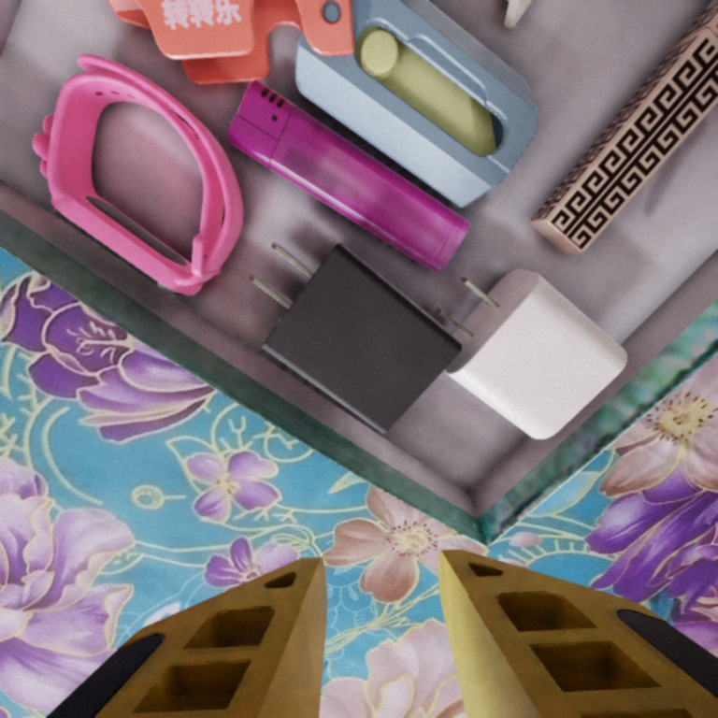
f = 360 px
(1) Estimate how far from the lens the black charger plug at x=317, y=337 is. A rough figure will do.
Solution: 11 cm
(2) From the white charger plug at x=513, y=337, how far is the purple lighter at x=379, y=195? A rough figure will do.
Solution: 6 cm
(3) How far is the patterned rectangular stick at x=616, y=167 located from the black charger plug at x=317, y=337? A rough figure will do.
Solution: 11 cm
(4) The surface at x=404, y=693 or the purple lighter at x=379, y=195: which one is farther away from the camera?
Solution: the surface at x=404, y=693
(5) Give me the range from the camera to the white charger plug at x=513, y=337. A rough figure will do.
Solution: 11 cm
